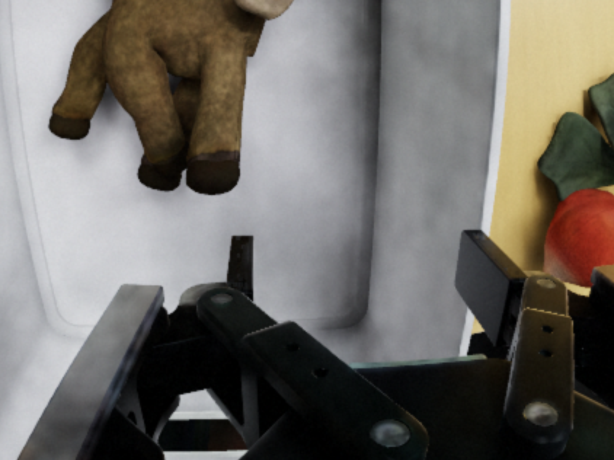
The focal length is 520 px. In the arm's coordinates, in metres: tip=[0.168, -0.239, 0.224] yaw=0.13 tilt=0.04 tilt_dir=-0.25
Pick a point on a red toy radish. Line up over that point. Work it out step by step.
Red toy radish: pixel (568, 163)
Where the gripper would land: (297, 129)
Gap right in the picture ≈ 0.213 m
Gap up in the picture ≈ -0.021 m
Picture right, in the arm's axes = (cos(yaw), sin(yaw)) = (cos(0.13), sin(0.13)) = (0.992, 0.130)
Picture up, in the arm's axes = (-sin(yaw), cos(yaw)) = (-0.130, 0.992)
Move = gap right × picture right + gap up × picture up = 0.213 × (0.992, 0.130) + (-0.021) × (-0.130, 0.992) = (0.214, 0.007) m
New position = tip + move = (0.168, -0.239) + (0.214, 0.007) = (0.382, -0.232) m
Distance to move = √(0.214² + 0.007²) = 0.214 m
Already lined up (within 0.02 m)? 0.214 ≥ 0.02, so no
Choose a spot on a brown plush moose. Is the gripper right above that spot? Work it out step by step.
Brown plush moose: pixel (170, 13)
Where the gripper would land: (297, 129)
Gap right in the picture ≈ -0.076 m
Gap up in the picture ≈ 0.081 m
Picture right, in the arm's axes = (cos(yaw), sin(yaw)) = (cos(0.13), sin(0.13)) = (0.992, 0.130)
Picture up, in the arm's axes = (-sin(yaw), cos(yaw)) = (-0.130, 0.992)
Move = gap right × picture right + gap up × picture up = -0.076 × (0.992, 0.130) + 0.081 × (-0.130, 0.992) = (-0.086, 0.070) m
New position = tip + move = (0.168, -0.239) + (-0.086, 0.070) = (0.082, -0.169) m
Distance to move = √((-0.086)² + 0.070²) = 0.111 m
Lined up (within 0.02 m)? 0.111 ≥ 0.02, so no
